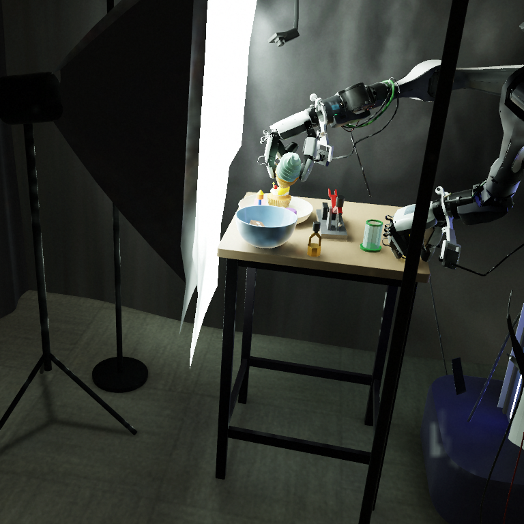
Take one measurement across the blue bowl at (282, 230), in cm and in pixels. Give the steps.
Actual span ≈ 13.5 cm
Opposite edges: (237, 227), (295, 227)
Span in the image = 295 - 237 = 58 px
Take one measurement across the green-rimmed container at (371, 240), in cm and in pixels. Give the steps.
Actual span ≈ 8.0 cm
Opposite edges: (370, 252), (373, 219)
Span in the image = √((373 - 370)² + (252 - 219)²) = 33 px
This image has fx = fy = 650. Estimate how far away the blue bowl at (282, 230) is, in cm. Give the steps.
Depth = focal length · actual span / span in the image = 650 · 13.5 / 58 = 151.3 cm
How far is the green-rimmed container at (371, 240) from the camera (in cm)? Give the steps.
Depth = focal length · actual span / span in the image = 650 · 8.0 / 33 = 157.6 cm
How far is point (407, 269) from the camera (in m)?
1.100
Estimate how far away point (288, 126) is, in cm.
149.1
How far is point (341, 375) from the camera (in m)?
2.070
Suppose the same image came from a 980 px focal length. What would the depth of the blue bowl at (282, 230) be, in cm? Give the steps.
Depth = focal length · actual span / span in the image = 980 · 13.5 / 58 = 228.1 cm
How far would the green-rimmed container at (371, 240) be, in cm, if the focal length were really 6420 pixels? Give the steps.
Depth = focal length · actual span / span in the image = 6420 · 8.0 / 33 = 1556.4 cm
